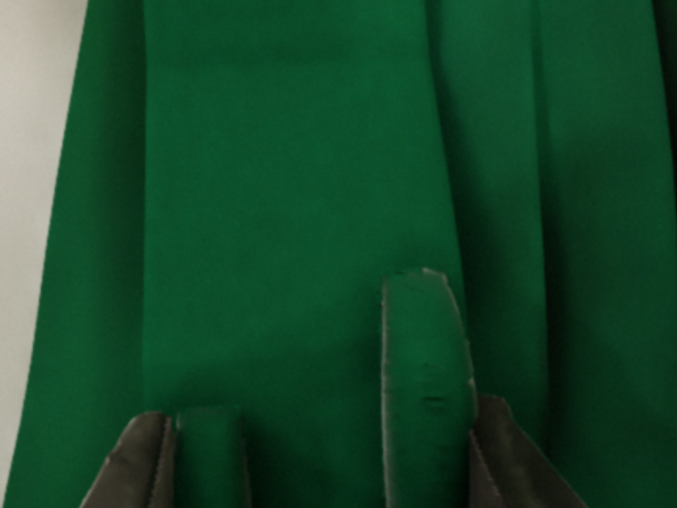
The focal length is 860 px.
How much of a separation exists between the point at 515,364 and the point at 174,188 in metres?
0.052

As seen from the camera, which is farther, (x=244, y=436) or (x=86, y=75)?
(x=86, y=75)

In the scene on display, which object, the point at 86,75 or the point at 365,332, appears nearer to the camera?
the point at 365,332

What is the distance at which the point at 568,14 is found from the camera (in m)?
0.124

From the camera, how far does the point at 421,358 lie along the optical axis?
0.311 ft

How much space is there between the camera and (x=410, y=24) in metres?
0.120

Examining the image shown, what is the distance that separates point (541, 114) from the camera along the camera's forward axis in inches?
4.89

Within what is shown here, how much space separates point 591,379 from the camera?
125 millimetres

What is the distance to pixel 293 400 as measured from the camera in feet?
0.349

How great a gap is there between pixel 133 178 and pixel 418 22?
1.89 inches

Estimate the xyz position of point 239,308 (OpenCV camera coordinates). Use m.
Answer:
(-0.012, 0.007, 0.108)

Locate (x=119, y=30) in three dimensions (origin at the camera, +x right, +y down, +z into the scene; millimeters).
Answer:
(-34, -35, 130)

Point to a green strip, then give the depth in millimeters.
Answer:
(291, 24), 120 millimeters

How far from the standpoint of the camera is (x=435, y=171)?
11.5cm

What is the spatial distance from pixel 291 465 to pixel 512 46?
0.065 metres

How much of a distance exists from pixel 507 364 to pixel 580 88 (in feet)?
0.132

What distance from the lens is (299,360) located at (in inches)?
4.19
